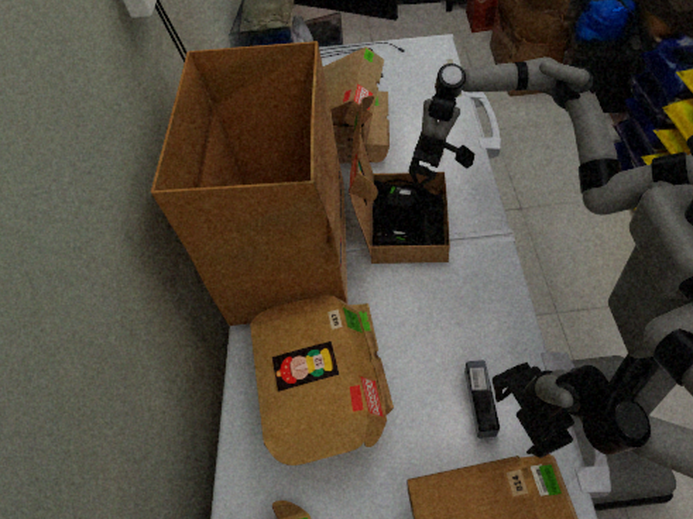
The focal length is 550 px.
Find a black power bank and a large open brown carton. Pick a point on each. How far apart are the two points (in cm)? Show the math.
Black power bank: at (474, 371), depth ≈ 118.9 cm
Large open brown carton: at (278, 175), depth ≈ 158.5 cm
Offset across the image ≈ 68.6 cm
Depth offset = 158.5 − 118.9 = 39.6 cm
Total distance = √(offset across the image² + depth offset²) = √(68.6² + 39.6²) = 79.2 cm
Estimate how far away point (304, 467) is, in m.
1.134
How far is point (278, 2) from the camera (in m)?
2.086
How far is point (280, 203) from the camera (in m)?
1.021
